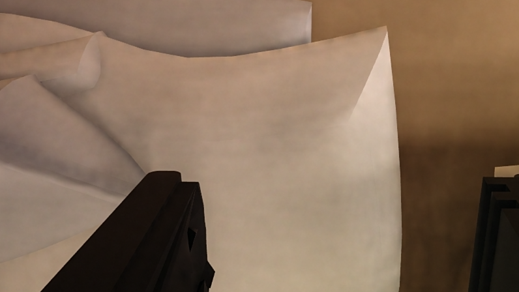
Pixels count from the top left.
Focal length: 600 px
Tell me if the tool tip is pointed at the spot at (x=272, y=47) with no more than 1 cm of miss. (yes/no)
no
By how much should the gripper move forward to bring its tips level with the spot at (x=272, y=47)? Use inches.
0.9 in
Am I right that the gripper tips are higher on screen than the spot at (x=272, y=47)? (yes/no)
no
